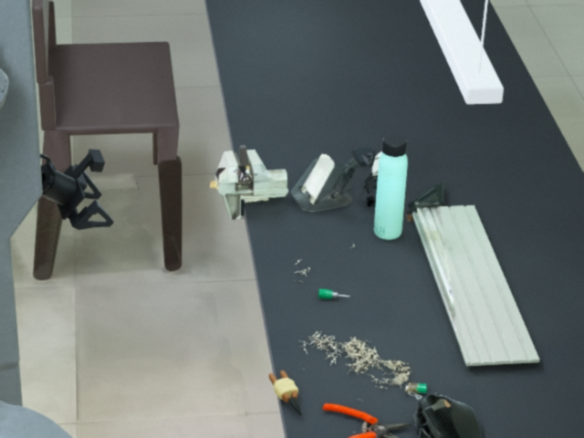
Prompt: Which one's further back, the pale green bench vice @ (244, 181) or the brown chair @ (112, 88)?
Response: The brown chair

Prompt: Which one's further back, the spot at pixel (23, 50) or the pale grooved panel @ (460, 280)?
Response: The pale grooved panel @ (460, 280)

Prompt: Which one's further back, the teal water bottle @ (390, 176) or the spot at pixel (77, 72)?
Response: The spot at pixel (77, 72)

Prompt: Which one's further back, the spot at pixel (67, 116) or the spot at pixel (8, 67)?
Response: The spot at pixel (67, 116)

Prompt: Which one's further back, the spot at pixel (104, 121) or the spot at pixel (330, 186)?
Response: The spot at pixel (104, 121)

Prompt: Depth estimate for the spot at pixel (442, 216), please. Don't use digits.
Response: Three hundred thirty-five centimetres

